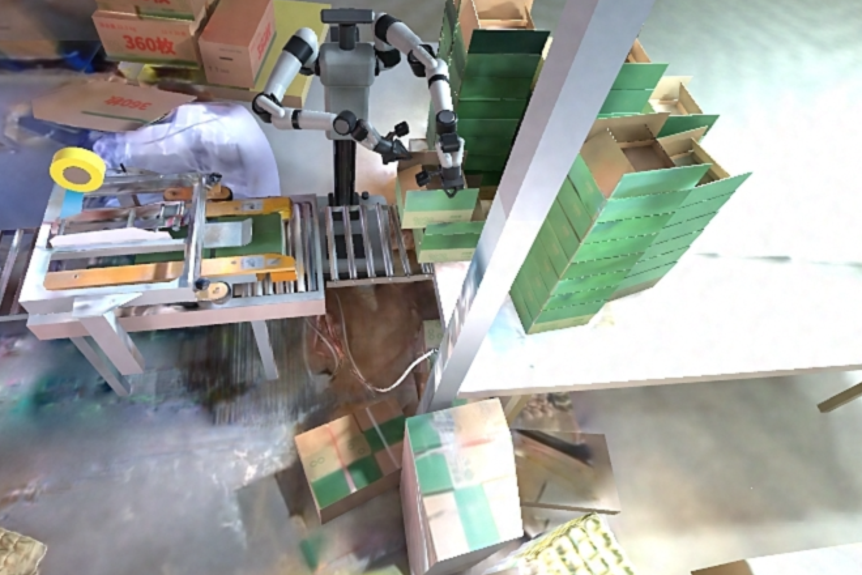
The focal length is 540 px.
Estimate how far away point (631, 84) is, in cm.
157.8
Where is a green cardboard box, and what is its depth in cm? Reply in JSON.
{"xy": [543, 260], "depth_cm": 169.3}
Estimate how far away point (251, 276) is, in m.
1.963
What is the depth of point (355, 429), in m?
2.119
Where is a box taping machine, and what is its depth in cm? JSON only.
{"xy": [119, 282], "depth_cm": 186.5}
